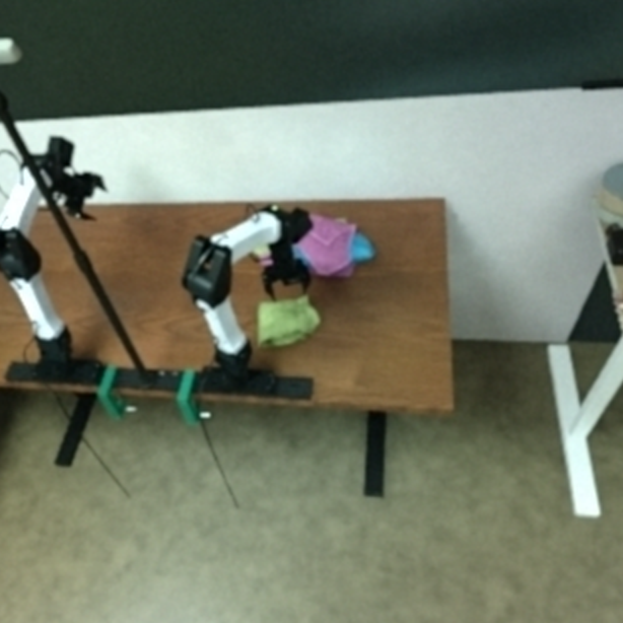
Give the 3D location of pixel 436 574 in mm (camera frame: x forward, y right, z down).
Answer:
(1914, 407, 872)

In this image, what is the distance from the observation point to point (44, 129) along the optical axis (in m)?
1.905

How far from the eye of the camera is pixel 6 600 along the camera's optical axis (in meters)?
1.897

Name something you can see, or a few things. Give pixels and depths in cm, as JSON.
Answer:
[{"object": "folded green cloth", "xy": [278, 322], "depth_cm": 165.6}]

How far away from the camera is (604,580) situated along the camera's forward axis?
188.9 cm

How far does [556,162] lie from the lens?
1.871 metres

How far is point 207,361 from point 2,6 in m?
1.147

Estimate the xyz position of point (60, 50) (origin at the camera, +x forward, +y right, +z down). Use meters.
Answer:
(1.704, -0.742, -0.762)

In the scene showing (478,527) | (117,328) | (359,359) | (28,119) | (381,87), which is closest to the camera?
(117,328)

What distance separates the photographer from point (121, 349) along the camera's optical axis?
1.668 meters

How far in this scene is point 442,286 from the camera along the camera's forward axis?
174.3cm

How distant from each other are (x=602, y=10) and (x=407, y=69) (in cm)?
45.6

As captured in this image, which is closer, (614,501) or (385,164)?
(385,164)

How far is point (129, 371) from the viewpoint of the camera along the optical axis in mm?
1590

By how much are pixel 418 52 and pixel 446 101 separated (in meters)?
0.165

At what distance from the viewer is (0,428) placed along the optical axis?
2372 mm

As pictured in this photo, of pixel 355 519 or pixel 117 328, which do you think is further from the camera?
pixel 355 519

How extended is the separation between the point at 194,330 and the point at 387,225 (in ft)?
2.310
